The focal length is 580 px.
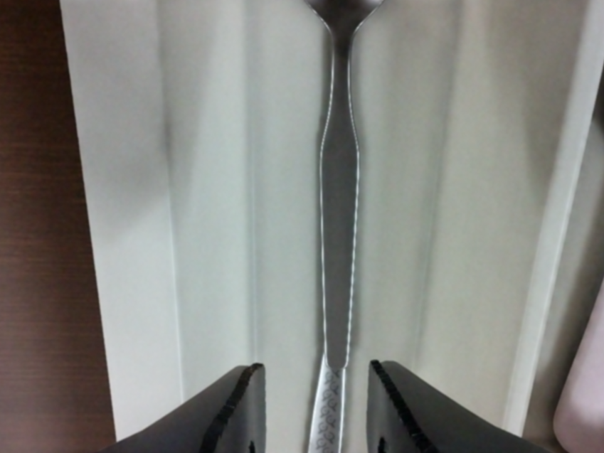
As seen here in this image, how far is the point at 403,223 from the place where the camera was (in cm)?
16.5

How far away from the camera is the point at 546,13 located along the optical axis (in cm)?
10.8

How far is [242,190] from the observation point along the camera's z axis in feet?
0.514

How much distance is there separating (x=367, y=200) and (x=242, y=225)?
35mm

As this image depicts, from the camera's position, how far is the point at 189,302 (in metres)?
0.129

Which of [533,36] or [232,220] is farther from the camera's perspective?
[232,220]

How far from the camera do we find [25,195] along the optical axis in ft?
0.549

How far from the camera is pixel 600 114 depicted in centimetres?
15.1

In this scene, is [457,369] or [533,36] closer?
[533,36]

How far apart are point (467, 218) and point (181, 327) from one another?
0.074 m

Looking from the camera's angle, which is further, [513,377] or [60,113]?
[60,113]

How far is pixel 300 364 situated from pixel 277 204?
0.054 m

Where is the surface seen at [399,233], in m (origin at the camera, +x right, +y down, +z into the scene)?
(0.028, 0.002, 0.166)

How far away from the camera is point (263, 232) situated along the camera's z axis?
0.167m

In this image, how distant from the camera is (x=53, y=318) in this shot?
0.600ft

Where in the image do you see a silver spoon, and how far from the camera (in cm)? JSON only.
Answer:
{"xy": [336, 134], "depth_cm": 15.3}

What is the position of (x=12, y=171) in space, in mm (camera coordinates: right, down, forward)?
(-81, -16, 165)

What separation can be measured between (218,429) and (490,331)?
97 millimetres
